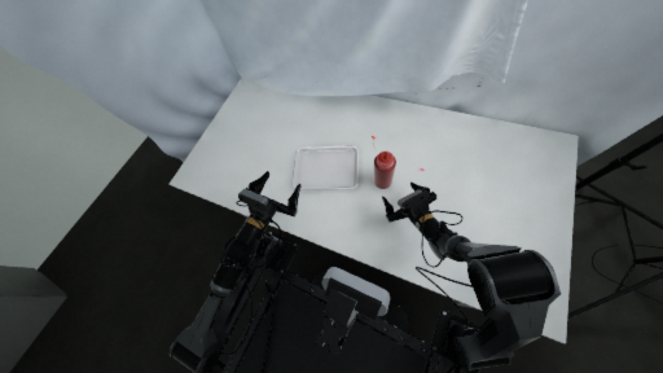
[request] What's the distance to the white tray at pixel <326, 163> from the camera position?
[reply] Depth: 0.958 metres.
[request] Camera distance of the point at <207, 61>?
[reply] Looks like 1.175 metres.
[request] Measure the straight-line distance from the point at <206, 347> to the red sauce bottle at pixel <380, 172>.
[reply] Approximately 0.643 metres.
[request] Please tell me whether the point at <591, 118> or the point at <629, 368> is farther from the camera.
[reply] The point at <629, 368> is deeper.
